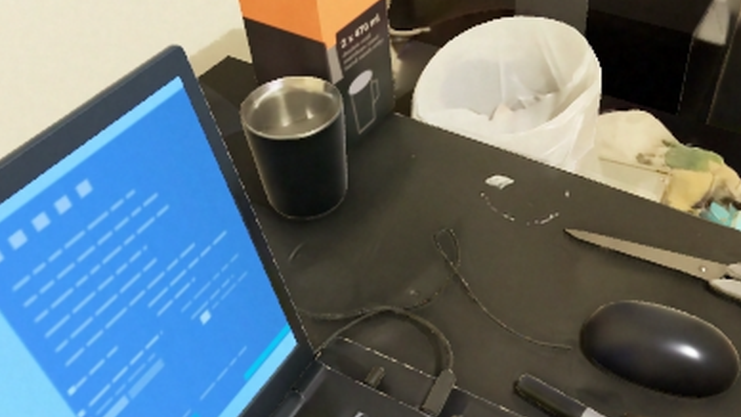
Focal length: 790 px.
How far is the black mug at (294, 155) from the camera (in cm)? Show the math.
Physical span ≈ 11.4 cm
Opposite edges: (289, 76), (299, 218)
Span in pixels = √((299 − 289)² + (218 − 76)²) = 142 px
Distance from the camera = focal length × physical span ÷ span in pixels = 790 × 11.4 ÷ 142 = 63.4 cm
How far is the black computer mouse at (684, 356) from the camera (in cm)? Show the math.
Physical span ≈ 10.2 cm
Opposite edges: (586, 324), (738, 374)
Span in pixels = √((738 − 586)² + (374 − 324)²) = 160 px
Distance from the camera = focal length × physical span ÷ span in pixels = 790 × 10.2 ÷ 160 = 50.4 cm
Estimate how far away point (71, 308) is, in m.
0.342
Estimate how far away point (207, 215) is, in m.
0.404
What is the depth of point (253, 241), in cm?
43.6
